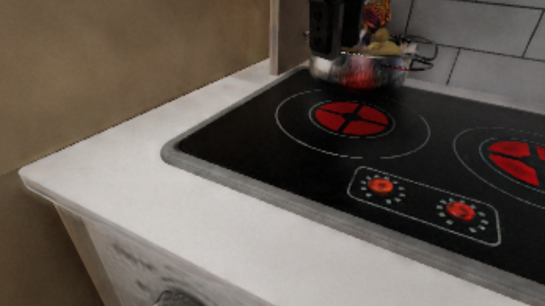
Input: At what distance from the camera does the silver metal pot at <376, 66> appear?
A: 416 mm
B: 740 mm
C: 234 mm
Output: C
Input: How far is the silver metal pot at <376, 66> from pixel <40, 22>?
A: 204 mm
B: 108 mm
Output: A
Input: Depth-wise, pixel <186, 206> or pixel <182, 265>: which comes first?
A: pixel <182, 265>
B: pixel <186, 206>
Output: A
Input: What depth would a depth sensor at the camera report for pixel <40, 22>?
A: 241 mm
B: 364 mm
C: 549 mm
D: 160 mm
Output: D
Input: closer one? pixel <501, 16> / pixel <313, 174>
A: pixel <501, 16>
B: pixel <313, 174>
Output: B
